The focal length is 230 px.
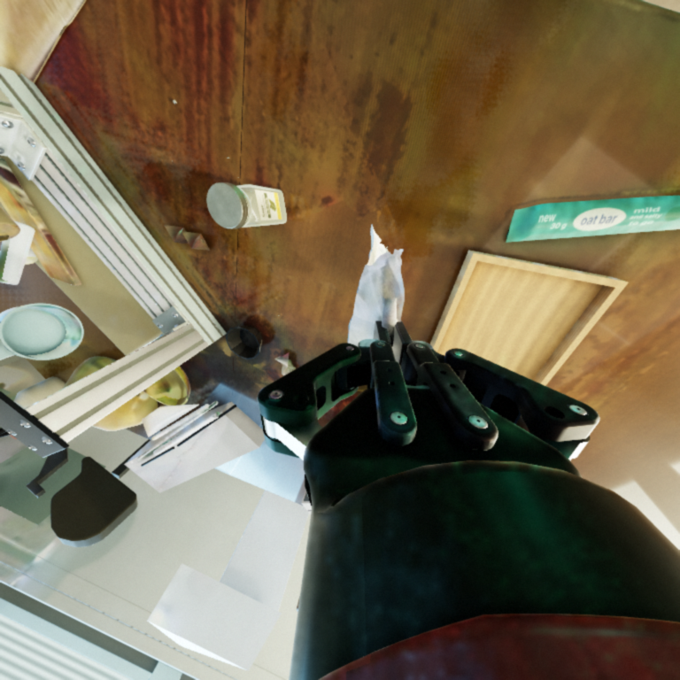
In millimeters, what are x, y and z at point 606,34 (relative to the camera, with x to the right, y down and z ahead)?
(235, -270, 204)

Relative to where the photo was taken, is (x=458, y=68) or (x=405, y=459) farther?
(x=458, y=68)

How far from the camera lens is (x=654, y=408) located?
1.132 feet

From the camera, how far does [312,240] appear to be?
34.6cm

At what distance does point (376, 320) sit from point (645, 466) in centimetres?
58.8

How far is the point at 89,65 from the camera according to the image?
12.11 inches

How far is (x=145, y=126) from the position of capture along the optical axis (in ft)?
1.071

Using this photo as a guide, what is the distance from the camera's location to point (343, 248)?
1.120 feet

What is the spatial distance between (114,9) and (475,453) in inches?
22.26

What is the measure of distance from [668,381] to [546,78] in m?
0.417

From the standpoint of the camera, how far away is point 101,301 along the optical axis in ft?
1.531

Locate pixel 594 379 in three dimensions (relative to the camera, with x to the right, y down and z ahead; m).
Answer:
(0.381, 0.059, 0.346)

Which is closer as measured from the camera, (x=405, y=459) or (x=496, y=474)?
(x=496, y=474)

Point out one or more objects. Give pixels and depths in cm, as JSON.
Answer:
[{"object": "flat yellow-brown strip", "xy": [8, 197], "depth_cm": 38.4}, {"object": "crumpled cloth", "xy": [371, 307], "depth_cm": 16.6}, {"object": "wooden tray wall", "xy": [462, 283], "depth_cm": 30.3}, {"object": "bottle", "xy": [260, 213], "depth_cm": 27.5}, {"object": "green flat strip", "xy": [614, 219], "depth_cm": 25.1}]

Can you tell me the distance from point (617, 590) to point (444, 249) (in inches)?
13.41

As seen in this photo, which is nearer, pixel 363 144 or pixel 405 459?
pixel 405 459

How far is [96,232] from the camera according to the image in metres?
0.372

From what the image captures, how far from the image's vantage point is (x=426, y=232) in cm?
30.7
